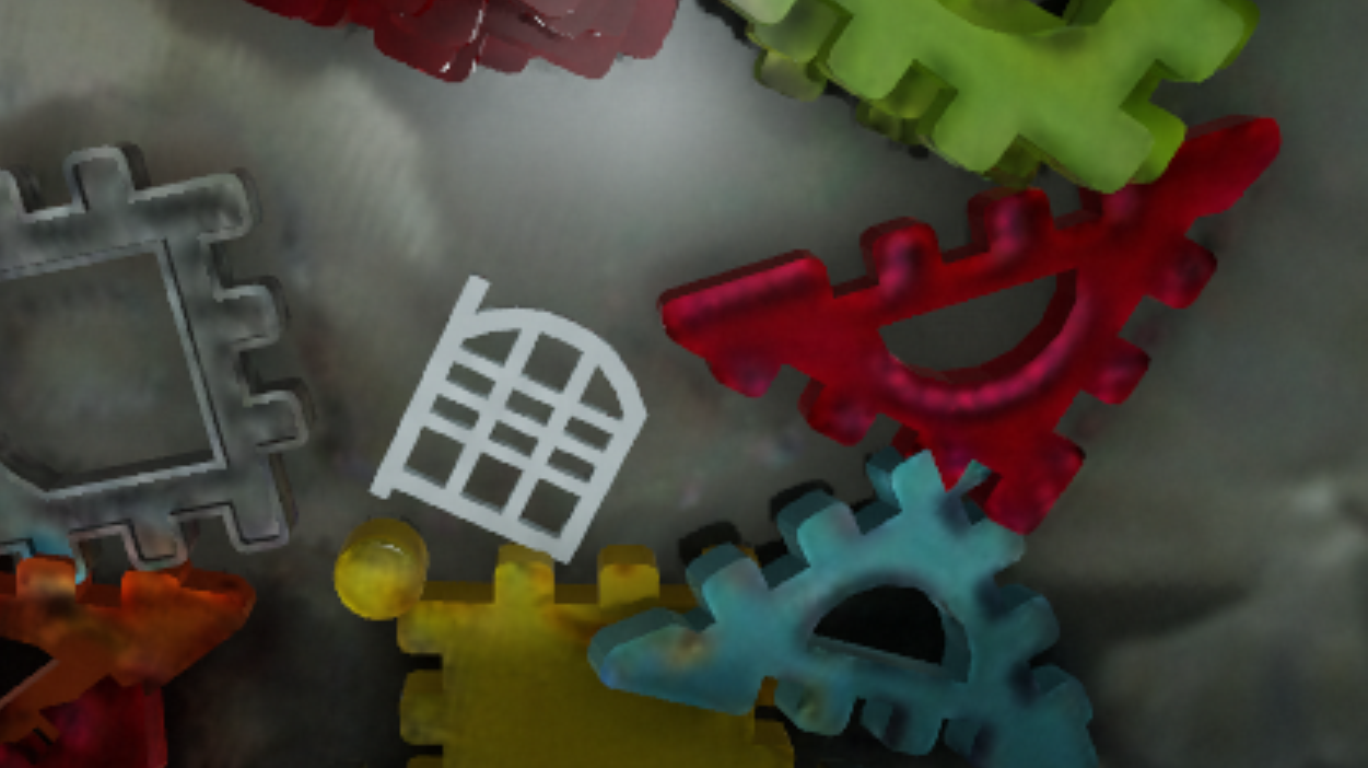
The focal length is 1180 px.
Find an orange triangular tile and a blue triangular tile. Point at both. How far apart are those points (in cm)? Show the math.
Orange triangular tile: pixel (116, 635), depth ≈ 15.9 cm
Blue triangular tile: pixel (956, 566), depth ≈ 15.4 cm
Gap in the image plane ≈ 11.1 cm
Depth gap = 15.9 - 15.4 = 0.5 cm
Total distance = √(gap in the image plane² + depth gap²) = √(11.1² + 0.5²) = 11.1 cm
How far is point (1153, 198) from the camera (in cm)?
14.1
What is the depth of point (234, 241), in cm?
15.1
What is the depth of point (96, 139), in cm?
14.8
